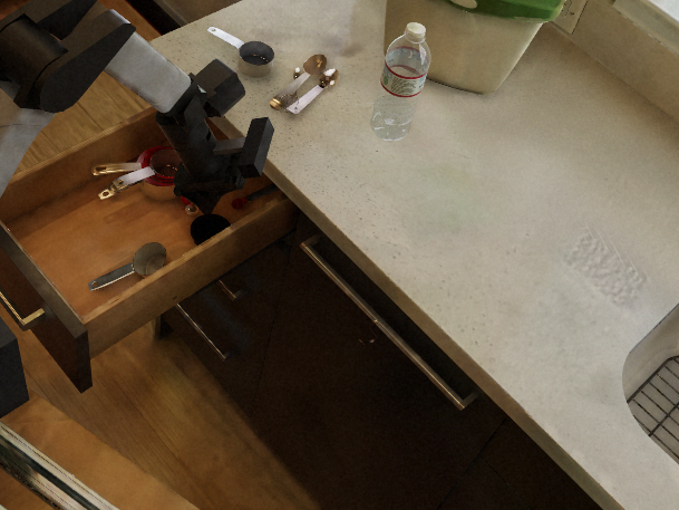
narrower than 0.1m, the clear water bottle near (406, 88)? yep
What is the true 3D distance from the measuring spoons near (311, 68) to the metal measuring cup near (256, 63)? 0.09m
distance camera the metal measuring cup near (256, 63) 1.42m
